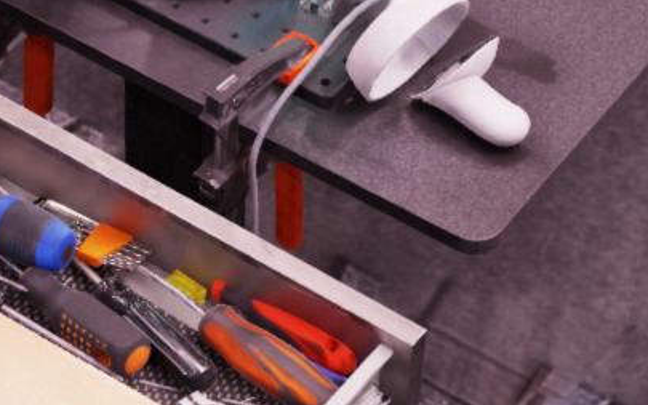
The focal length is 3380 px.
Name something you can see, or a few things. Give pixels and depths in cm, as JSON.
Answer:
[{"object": "hand controller", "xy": [394, 48], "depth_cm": 225.6}, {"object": "orange hex key holder", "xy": [109, 240], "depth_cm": 221.2}, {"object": "orange grey tool handle", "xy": [248, 349], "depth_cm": 213.7}]

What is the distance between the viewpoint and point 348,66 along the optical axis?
229.2 centimetres

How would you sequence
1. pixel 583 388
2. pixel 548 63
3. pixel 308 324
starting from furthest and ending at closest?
pixel 583 388 > pixel 548 63 > pixel 308 324

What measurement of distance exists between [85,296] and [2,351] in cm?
16.2

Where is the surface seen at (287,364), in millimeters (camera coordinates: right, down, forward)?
(-23, 102, 2126)

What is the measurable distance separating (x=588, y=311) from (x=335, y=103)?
3.063 feet

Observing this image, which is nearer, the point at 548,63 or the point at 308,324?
the point at 308,324

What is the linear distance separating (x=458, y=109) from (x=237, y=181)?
6.42 inches

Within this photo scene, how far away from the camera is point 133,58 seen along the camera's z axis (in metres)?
2.350

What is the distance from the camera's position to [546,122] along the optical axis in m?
2.321

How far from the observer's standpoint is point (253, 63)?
7.511ft

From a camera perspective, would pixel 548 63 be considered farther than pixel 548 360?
No

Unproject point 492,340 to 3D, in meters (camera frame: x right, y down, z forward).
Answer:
(0.158, 0.129, 3.177)

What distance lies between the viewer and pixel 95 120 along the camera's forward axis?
3350 mm

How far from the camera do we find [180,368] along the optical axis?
213.6 cm

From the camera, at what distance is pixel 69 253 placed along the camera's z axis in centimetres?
218.6

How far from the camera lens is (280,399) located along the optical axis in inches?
83.84

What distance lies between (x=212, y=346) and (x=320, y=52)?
26.0cm
